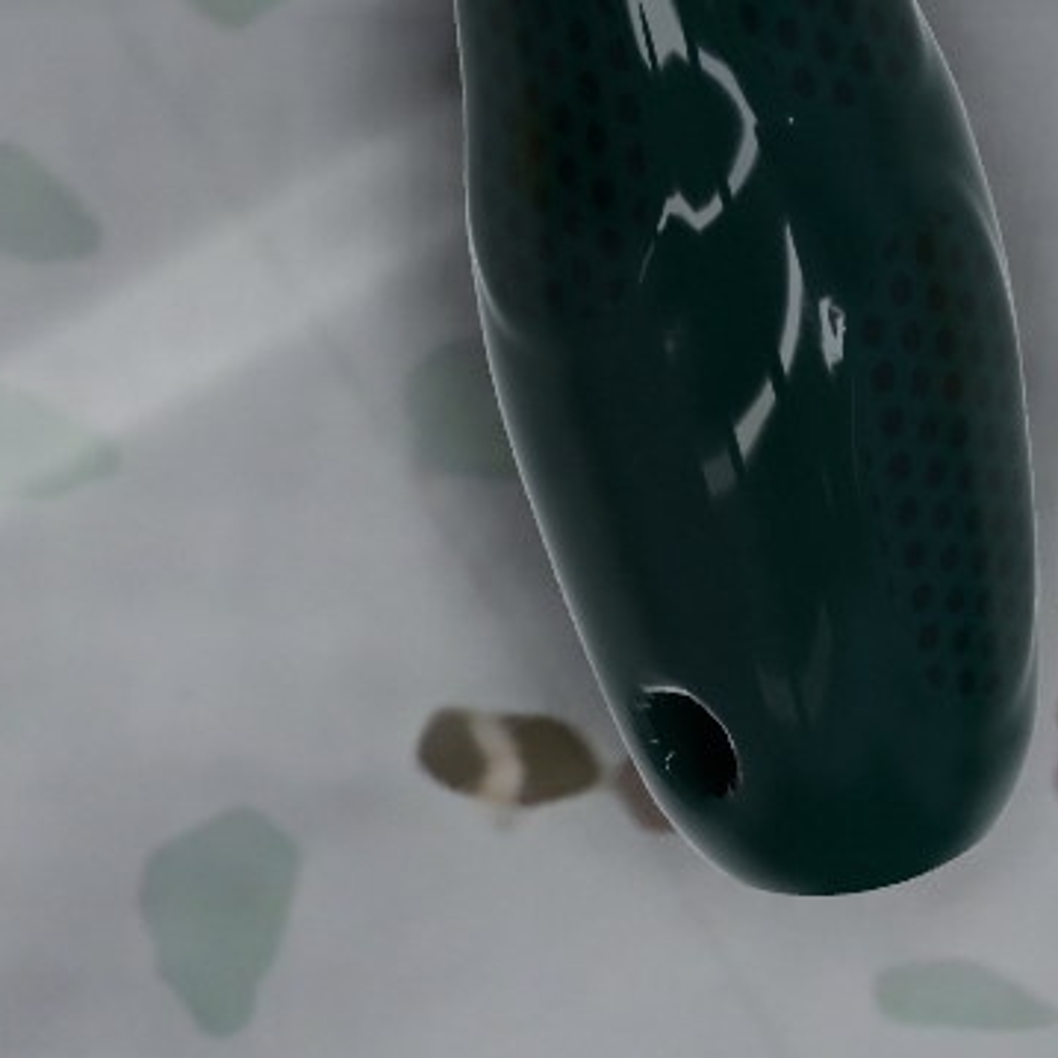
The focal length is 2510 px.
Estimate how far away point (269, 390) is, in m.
0.171
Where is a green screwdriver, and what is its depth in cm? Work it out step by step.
Position in the image: (750, 517)
Endpoints: (519, 466), (1025, 394)
Apparent size = sqrt((1025 - 519)^2 + (466 - 394)^2) = 511 px
Actual size ≈ 3.0 cm
Depth = focal length * actual size / apparent size = 2510 * 3.0 / 511 = 14.7 cm
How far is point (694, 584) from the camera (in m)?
0.146
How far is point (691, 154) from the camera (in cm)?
13.4
